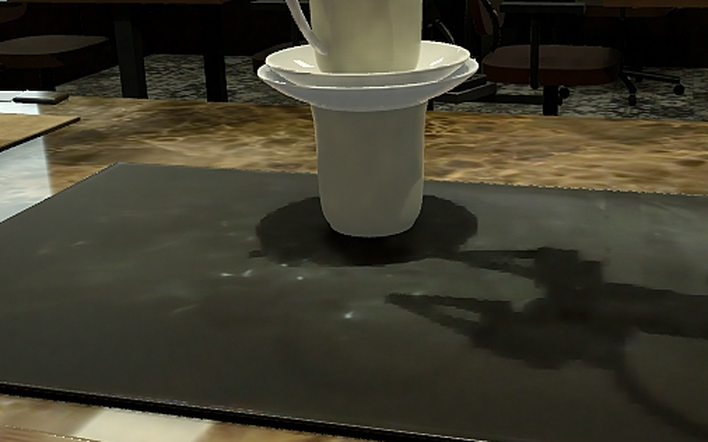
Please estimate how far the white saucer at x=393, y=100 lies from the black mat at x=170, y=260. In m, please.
0.193 meters

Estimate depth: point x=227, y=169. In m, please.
0.866 meters

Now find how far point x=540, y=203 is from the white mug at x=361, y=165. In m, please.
0.170 meters

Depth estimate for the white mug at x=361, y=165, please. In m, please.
0.660 meters

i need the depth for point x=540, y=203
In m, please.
0.745 meters

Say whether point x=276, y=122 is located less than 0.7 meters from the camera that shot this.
Nope

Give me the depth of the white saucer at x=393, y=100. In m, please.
0.618 meters

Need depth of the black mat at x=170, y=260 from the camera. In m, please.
0.656 meters

